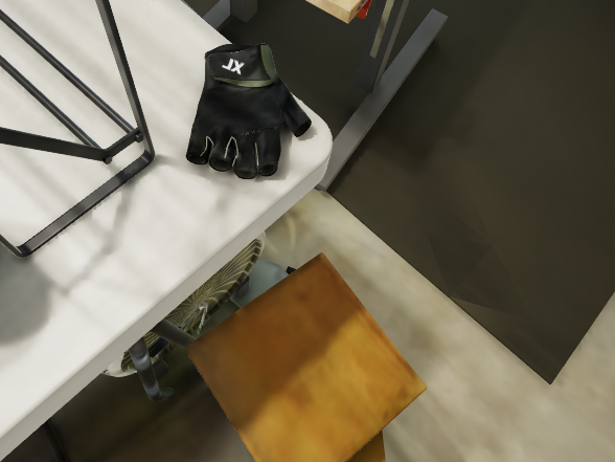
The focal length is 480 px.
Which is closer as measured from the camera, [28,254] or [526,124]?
[28,254]

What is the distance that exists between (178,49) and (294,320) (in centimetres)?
45.0

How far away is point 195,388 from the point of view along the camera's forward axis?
1259mm

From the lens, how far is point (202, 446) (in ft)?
3.937

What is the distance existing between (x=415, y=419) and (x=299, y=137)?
984 millimetres

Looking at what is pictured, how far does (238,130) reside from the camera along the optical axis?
0.553 m

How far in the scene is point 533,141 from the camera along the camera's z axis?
1.740 meters

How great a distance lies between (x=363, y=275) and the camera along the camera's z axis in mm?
1456

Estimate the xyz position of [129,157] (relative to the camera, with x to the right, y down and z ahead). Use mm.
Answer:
(-202, -83, 550)

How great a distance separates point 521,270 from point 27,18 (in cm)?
141.0

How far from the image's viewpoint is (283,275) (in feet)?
4.468

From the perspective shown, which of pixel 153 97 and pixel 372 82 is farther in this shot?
pixel 372 82

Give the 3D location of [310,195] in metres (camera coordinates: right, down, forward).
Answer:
(0.008, -0.113, 1.554)

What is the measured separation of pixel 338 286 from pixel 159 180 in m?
0.410

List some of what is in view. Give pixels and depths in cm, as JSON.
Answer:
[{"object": "side table", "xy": [296, 343], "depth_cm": 80.0}]

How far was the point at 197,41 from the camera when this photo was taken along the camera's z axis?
0.634 meters

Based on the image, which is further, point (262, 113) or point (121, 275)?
point (262, 113)

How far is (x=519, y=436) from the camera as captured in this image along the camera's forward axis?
1.303 metres
